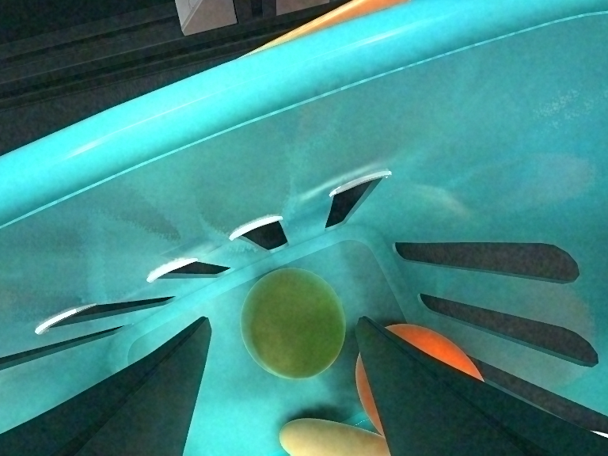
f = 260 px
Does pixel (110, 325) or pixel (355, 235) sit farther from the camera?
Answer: Pixel (355, 235) is further.
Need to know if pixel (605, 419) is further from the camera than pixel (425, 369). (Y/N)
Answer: Y
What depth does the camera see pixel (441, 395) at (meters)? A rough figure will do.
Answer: 0.06m or so.
